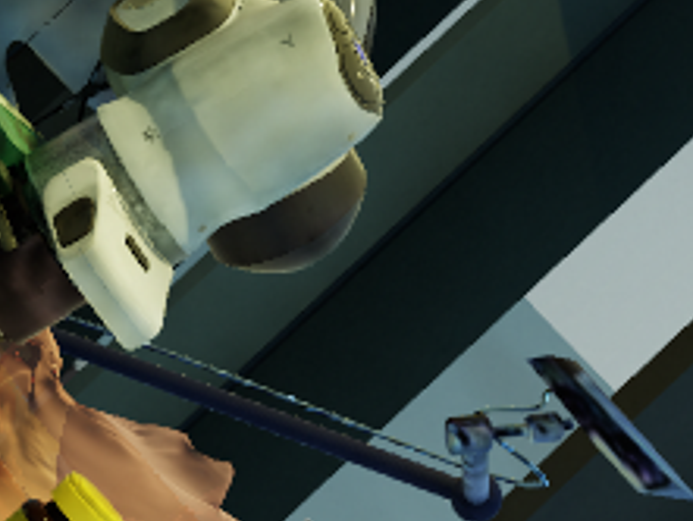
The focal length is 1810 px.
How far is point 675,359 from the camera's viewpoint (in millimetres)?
2115

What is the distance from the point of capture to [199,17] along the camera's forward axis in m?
0.932

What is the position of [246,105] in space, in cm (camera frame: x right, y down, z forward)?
(-4.9, -7.6, 88.4)

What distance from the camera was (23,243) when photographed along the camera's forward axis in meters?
0.896

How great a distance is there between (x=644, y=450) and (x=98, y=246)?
0.833 m

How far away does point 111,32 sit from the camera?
0.966 metres

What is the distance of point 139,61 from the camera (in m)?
0.932

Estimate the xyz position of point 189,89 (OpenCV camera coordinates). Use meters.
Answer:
(-0.077, -0.084, 0.891)

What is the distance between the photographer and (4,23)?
1539 mm

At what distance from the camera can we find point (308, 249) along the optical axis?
39.95 inches

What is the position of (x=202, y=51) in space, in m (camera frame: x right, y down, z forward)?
(-0.072, -0.104, 0.907)

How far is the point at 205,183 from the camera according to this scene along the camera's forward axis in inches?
35.17

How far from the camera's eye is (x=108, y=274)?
850mm
